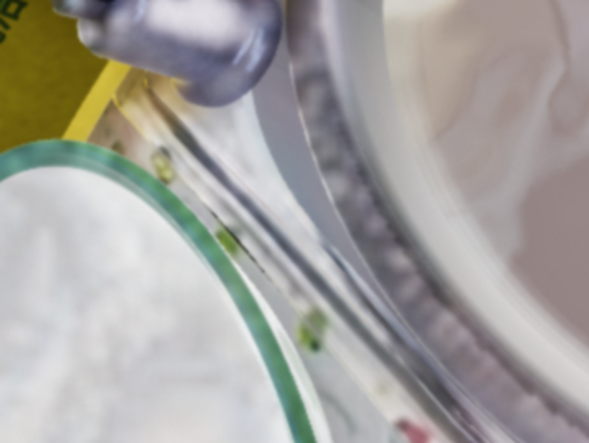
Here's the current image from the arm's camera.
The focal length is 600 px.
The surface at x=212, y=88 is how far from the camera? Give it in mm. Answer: The scene depth at the surface at x=212, y=88 is 199 millimetres.
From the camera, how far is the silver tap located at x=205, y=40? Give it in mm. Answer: Measured from the camera, the silver tap located at x=205, y=40 is 181 millimetres away.
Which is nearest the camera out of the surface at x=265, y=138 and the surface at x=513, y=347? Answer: Of the surface at x=265, y=138 and the surface at x=513, y=347, nearest the camera position is the surface at x=513, y=347.
